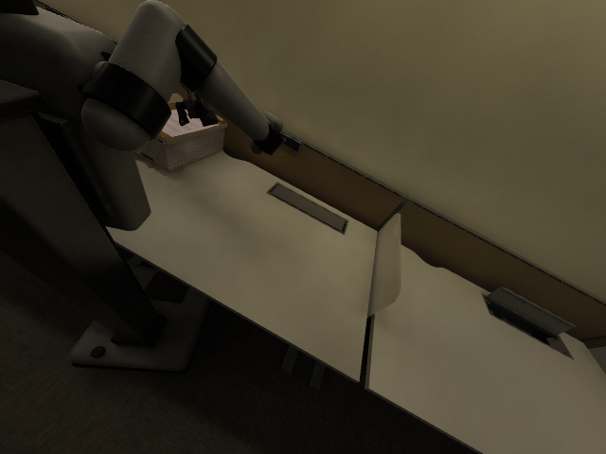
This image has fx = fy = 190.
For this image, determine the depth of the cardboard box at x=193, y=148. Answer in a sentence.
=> Judging by eye, the cardboard box at x=193, y=148 is 0.975 m from the camera.
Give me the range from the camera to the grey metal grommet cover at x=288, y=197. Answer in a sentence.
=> From the viewpoint of this photo, the grey metal grommet cover at x=288, y=197 is 1.110 m away.
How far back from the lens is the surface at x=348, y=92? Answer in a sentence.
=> The depth of the surface at x=348, y=92 is 0.887 m.
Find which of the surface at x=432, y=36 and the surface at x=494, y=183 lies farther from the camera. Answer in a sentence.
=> As for the surface at x=432, y=36 and the surface at x=494, y=183, the farther away is the surface at x=494, y=183.
